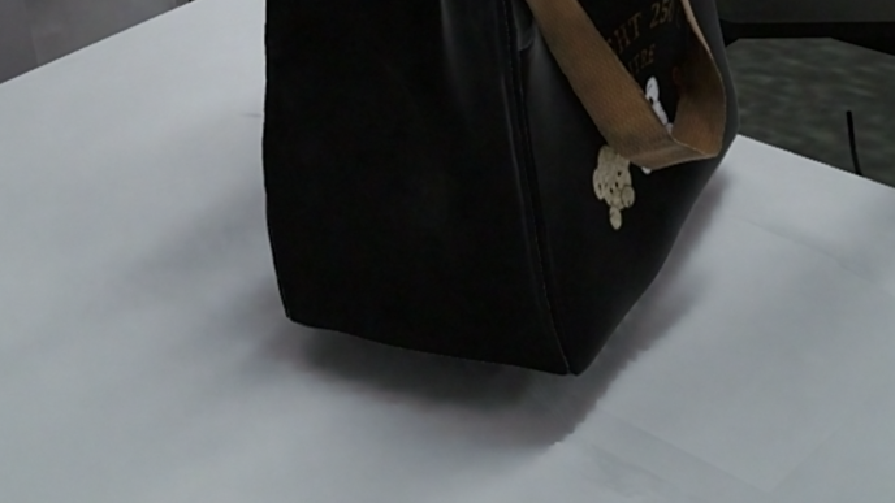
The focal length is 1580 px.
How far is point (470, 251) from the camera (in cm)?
70.3
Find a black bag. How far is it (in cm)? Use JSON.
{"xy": [586, 107], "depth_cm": 71.4}
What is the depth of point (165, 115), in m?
1.027
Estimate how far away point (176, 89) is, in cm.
106.0
